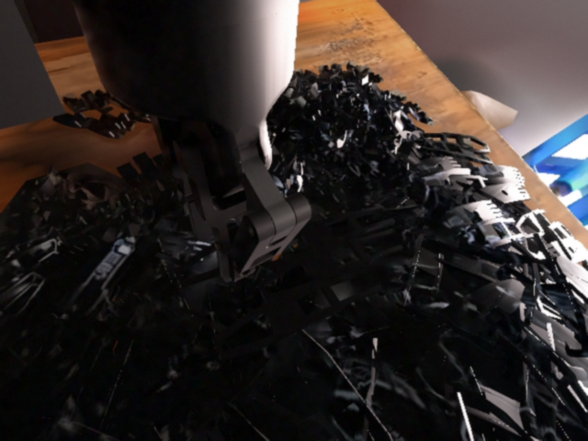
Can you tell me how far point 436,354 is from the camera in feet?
0.68

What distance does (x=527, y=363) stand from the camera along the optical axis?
0.680ft

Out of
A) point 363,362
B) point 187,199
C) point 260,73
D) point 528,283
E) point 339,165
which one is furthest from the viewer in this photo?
point 339,165

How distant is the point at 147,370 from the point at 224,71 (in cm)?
16.1

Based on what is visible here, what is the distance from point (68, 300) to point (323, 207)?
18.3 cm

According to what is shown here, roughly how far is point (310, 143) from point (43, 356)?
23.9 cm

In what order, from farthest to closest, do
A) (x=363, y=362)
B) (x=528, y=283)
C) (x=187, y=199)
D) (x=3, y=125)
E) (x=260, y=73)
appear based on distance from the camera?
(x=528, y=283)
(x=187, y=199)
(x=363, y=362)
(x=260, y=73)
(x=3, y=125)

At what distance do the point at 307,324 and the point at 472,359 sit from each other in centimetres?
9.9

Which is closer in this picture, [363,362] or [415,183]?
[363,362]

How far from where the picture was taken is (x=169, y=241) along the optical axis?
0.26m

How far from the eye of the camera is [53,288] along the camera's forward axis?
227 millimetres

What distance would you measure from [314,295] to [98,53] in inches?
6.87

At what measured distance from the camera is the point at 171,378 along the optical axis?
0.19 metres

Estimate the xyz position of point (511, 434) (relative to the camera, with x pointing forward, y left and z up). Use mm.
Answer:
(184, -111, -109)

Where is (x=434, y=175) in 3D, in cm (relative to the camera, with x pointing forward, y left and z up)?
(32.1, -12.5, 4.0)

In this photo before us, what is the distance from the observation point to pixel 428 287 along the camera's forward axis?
0.24 meters

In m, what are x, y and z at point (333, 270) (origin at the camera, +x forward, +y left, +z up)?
(0.232, -0.025, -0.032)

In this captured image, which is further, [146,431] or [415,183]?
[415,183]

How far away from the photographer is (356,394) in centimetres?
18.5

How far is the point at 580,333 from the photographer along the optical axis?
0.769 feet

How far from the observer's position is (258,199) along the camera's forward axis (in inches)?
5.40

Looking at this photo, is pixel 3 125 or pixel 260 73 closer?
pixel 3 125

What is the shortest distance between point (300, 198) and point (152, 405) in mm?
134
